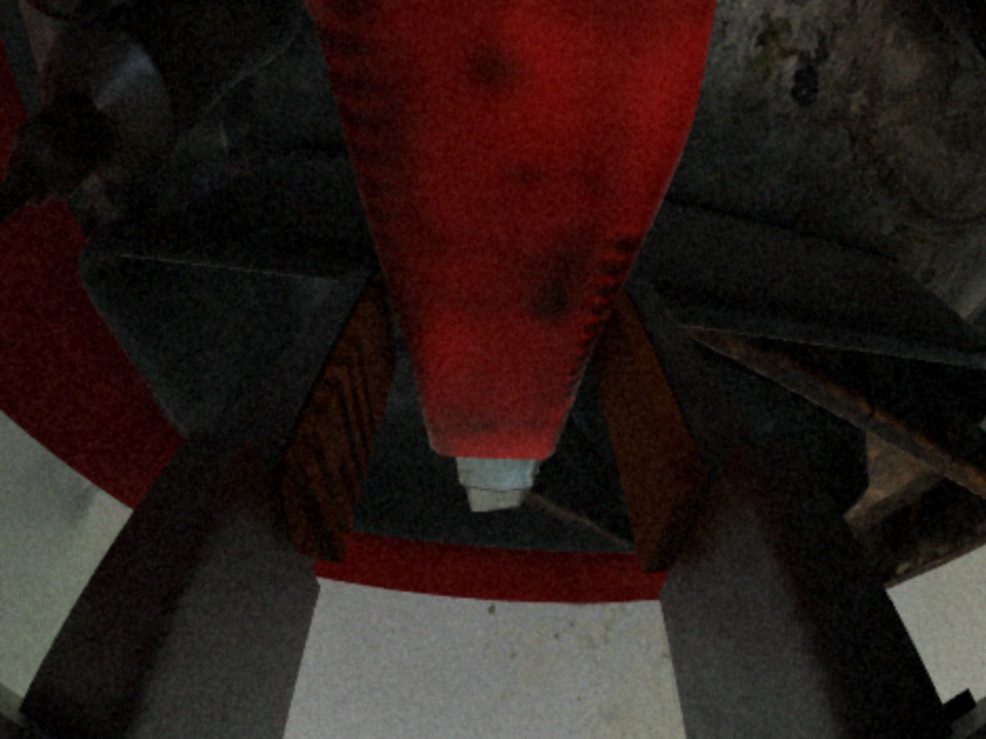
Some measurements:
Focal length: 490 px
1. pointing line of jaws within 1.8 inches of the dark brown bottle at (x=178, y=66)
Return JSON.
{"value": false}
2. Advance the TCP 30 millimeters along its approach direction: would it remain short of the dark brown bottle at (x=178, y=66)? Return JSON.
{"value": true}
